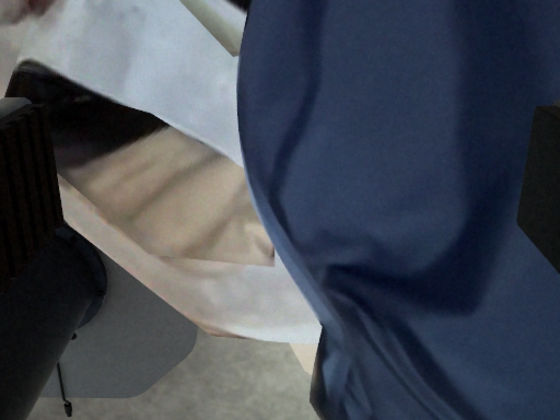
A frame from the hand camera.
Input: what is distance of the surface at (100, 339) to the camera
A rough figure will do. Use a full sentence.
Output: From where the picture was taken, the surface at (100, 339) is about 102 cm away.
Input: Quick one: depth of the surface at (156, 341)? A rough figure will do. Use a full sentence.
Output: In this image, the depth of the surface at (156, 341) is roughly 102 cm.
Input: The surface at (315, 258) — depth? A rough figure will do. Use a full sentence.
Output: Judging by eye, the surface at (315, 258) is 23 cm from the camera.
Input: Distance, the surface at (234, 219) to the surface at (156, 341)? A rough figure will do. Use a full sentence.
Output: The distance separating the surface at (234, 219) and the surface at (156, 341) is roughly 66 cm.
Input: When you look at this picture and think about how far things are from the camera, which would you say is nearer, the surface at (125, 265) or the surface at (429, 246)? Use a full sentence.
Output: Of the surface at (125, 265) and the surface at (429, 246), the shallower in depth is the surface at (429, 246).
